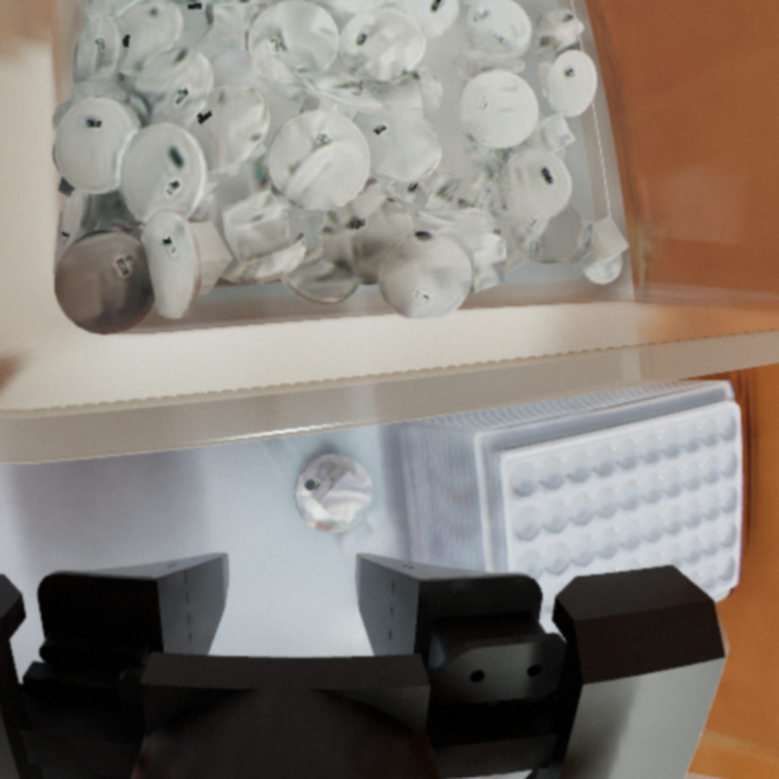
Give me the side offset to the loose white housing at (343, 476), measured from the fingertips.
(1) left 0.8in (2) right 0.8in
(2)
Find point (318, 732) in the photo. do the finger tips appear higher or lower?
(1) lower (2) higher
(2)
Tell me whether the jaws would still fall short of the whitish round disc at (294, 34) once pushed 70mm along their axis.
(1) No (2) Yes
(1)
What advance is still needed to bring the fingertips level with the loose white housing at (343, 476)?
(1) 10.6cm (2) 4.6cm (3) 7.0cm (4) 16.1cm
(2)
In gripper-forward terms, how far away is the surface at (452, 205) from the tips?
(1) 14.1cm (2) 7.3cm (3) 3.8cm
(2)
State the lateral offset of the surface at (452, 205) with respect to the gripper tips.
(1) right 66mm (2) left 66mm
(1)
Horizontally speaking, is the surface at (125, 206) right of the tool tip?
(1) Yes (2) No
(2)
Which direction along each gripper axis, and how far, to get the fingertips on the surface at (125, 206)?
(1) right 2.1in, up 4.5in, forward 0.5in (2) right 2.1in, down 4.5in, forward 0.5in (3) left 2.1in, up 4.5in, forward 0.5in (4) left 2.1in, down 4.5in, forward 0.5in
(3)
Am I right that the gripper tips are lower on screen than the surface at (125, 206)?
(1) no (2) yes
(2)
